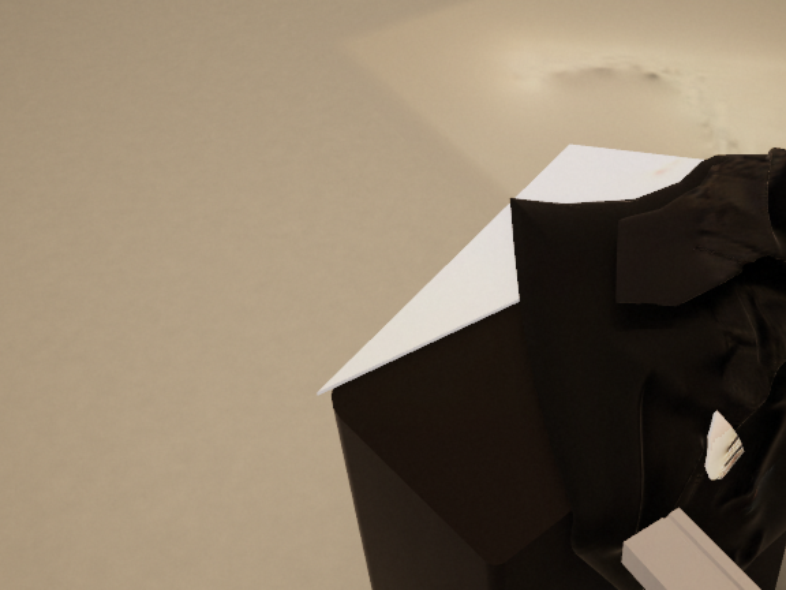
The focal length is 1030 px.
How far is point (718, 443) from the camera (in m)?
0.67
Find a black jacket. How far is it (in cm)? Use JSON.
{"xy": [773, 363], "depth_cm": 71.6}
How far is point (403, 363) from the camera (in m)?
0.79
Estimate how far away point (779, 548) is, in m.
1.09
